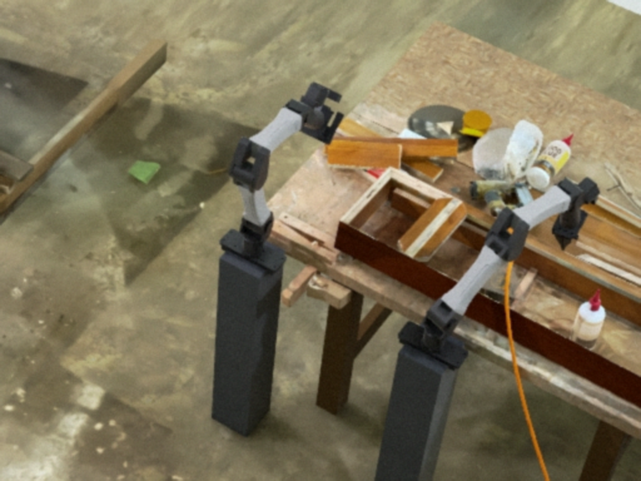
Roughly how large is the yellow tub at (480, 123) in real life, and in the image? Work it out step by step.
True size ≈ 10.1 cm
Edge pixels: (475, 140), (478, 110)
Size in the image = √((478 − 475)² + (140 − 110)²) = 30 px
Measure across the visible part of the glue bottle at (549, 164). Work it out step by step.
True size ≈ 7.4 cm
Edge pixels: (538, 156), (557, 171)
Size in the image = √((557 − 538)² + (171 − 156)²) = 24 px
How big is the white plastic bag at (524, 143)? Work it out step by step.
True size ≈ 18.9 cm
Edge pixels: (509, 179), (533, 124)
Size in the image = √((533 − 509)² + (179 − 124)²) = 60 px
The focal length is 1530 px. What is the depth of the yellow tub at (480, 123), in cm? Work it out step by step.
Distance from the camera = focal length × true size ÷ size in the image = 1530 × 10.1 ÷ 30 = 515.1 cm
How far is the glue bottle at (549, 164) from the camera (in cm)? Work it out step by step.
Distance from the camera = focal length × true size ÷ size in the image = 1530 × 7.4 ÷ 24 = 471.8 cm
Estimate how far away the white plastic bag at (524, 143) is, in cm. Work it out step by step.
Distance from the camera = focal length × true size ÷ size in the image = 1530 × 18.9 ÷ 60 = 481.9 cm
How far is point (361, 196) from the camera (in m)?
4.732
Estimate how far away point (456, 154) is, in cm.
480.9
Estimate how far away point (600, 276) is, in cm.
441.7
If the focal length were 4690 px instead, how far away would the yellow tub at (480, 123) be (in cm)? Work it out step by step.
Distance from the camera = focal length × true size ÷ size in the image = 4690 × 10.1 ÷ 30 = 1579.0 cm
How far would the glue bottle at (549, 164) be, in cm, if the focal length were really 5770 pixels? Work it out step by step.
Distance from the camera = focal length × true size ÷ size in the image = 5770 × 7.4 ÷ 24 = 1779.1 cm
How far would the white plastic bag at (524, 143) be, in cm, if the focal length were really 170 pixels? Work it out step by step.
Distance from the camera = focal length × true size ÷ size in the image = 170 × 18.9 ÷ 60 = 53.5 cm
